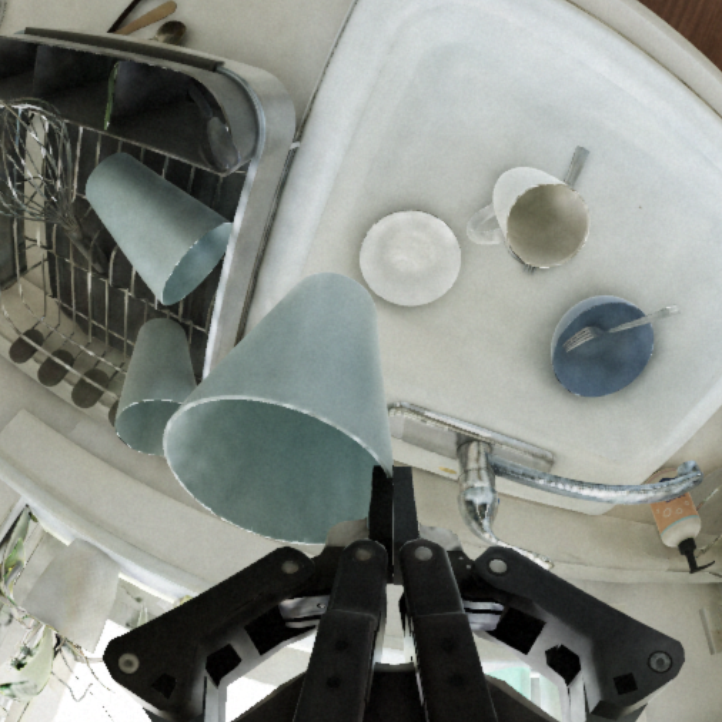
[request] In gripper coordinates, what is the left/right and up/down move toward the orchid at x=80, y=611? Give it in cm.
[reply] Left by 28.8 cm, down by 22.9 cm.
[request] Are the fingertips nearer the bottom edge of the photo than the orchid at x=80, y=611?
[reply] No.
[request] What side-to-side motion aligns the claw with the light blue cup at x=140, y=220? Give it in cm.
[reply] Left by 19.0 cm.
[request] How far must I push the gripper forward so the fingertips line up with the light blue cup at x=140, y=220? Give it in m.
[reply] About 0.156 m.
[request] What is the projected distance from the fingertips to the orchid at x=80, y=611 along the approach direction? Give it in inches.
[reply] About 1.2 in.
